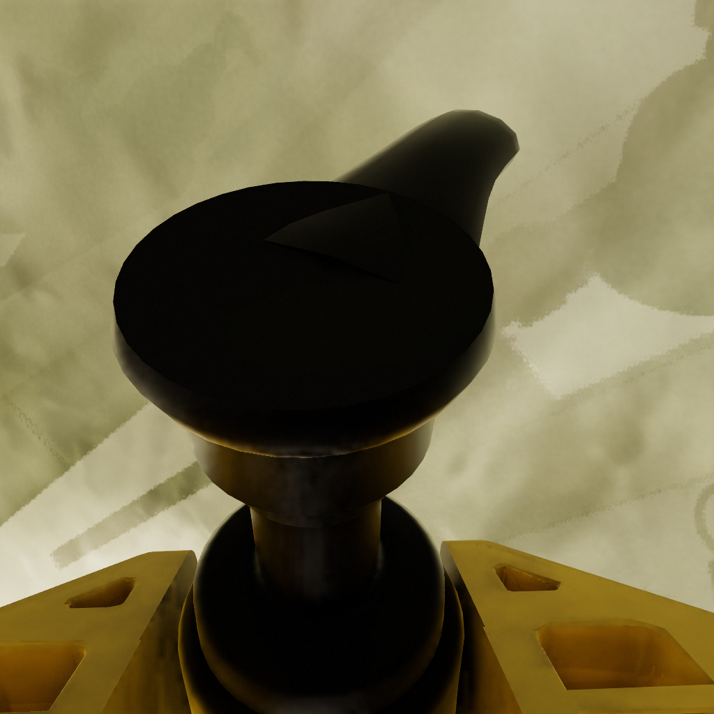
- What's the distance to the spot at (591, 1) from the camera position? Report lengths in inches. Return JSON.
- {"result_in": 7.2}
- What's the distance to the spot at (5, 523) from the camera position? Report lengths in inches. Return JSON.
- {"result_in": 19.8}
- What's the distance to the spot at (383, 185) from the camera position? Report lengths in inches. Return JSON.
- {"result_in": 2.4}
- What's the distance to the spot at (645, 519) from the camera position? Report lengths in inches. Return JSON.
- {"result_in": 9.9}
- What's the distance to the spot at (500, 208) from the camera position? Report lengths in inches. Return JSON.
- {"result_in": 8.7}
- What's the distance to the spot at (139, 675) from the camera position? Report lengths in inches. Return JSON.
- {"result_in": 2.7}
